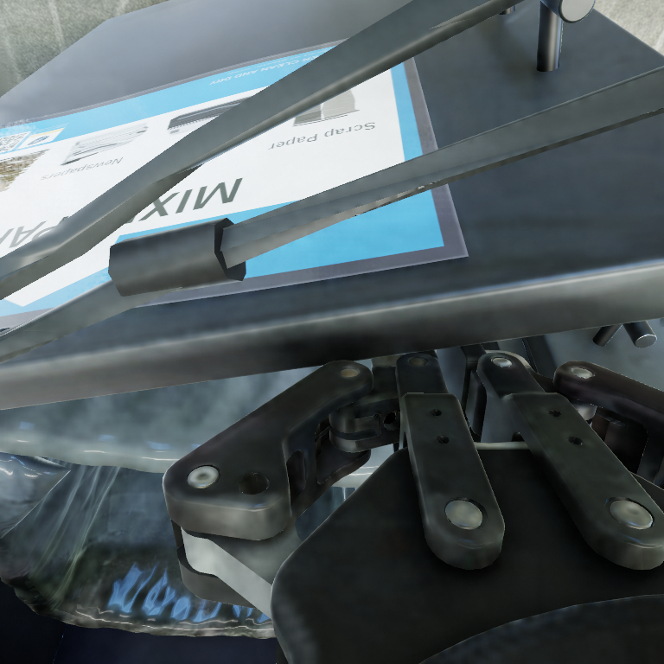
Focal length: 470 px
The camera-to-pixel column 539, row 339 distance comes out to 0.315 m.
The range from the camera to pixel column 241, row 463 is 0.089 m.
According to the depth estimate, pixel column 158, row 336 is 0.137 m from the camera.
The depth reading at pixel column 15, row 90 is 0.444 m.
